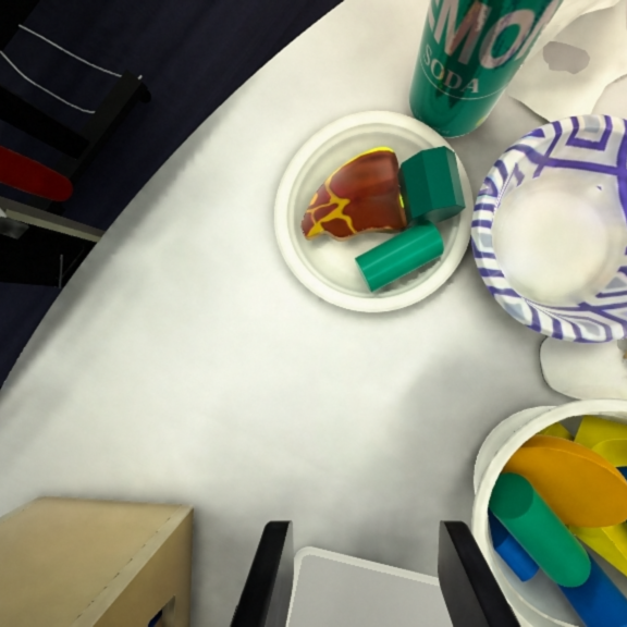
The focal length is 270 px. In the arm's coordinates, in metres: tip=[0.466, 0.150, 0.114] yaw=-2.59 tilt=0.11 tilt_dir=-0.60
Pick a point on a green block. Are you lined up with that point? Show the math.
Green block: pixel (423, 183)
Where the gripper would land: (360, 398)
Error right in the picture ≈ 0.043 m
Error up in the picture ≈ 0.157 m
Picture right, in the arm's axes = (cos(yaw), sin(yaw)) = (cos(-2.59), sin(-2.59)) = (-0.852, -0.524)
Picture up, in the arm's axes = (-sin(yaw), cos(yaw)) = (0.524, -0.852)
Move = error right * picture right + error up * picture up = 0.043 * (-0.852, -0.524) + 0.157 * (0.524, -0.852) = (0.046, -0.156) m
Goal = tip + move = (0.466, 0.150) + (0.046, -0.156) = (0.512, -0.006) m
Distance to move = sqrt(0.046^2 + (-0.156)^2) = 0.163 m
Lined up (within 0.02 m)? 0.163 >= 0.02, so no
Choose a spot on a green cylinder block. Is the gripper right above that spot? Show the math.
Green cylinder block: pixel (389, 266)
Where the gripper would land: (360, 398)
Error right in the picture ≈ 0.020 m
Error up in the picture ≈ 0.104 m
Picture right, in the arm's axes = (cos(yaw), sin(yaw)) = (cos(-2.59), sin(-2.59)) = (-0.852, -0.524)
Picture up, in the arm's axes = (-sin(yaw), cos(yaw)) = (0.524, -0.852)
Move = error right * picture right + error up * picture up = 0.020 * (-0.852, -0.524) + 0.104 * (0.524, -0.852) = (0.037, -0.099) m
Goal = tip + move = (0.466, 0.150) + (0.037, -0.099) = (0.503, 0.051) m
Distance to move = sqrt(0.037^2 + (-0.099)^2) = 0.106 m
Lined up (within 0.02 m)? 0.106 >= 0.02, so no
